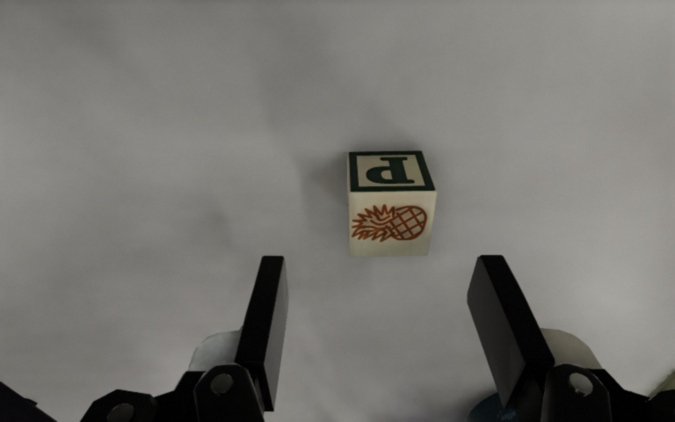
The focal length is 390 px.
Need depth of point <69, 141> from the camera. 15.3 centimetres
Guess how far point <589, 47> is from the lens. 13.2 centimetres
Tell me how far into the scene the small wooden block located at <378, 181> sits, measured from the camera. 13.5 centimetres
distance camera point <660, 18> 12.6 centimetres
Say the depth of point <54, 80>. 13.9 centimetres
